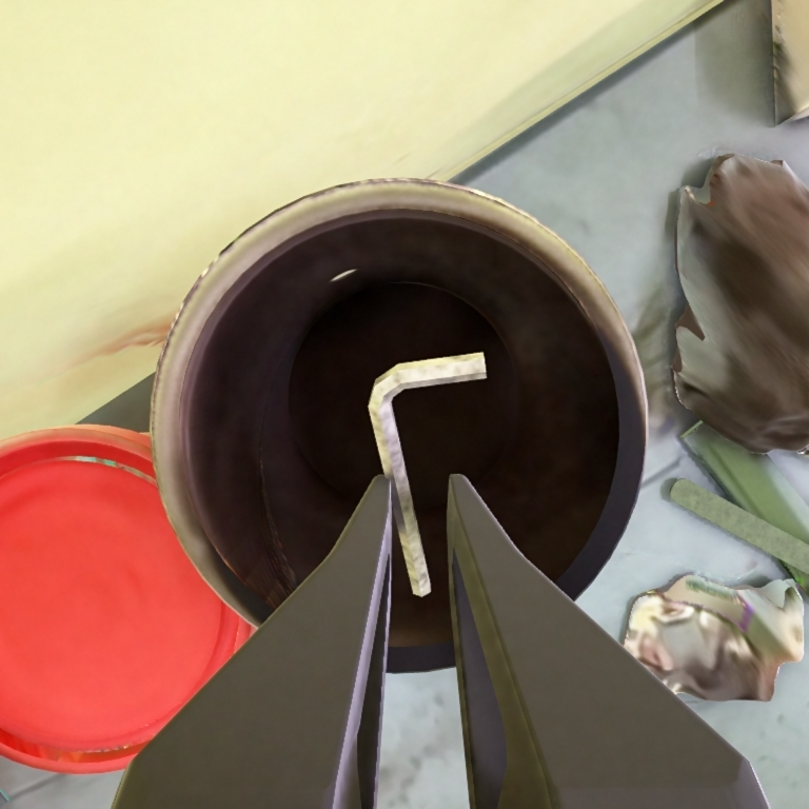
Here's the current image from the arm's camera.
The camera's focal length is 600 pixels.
### left or right of the jaws: the long green strip located at (777, 548)
right

### How far away along the pointing direction is the long green strip located at (777, 548) from the gripper fingertips? Say it as you would aloud.
ninety-nine millimetres

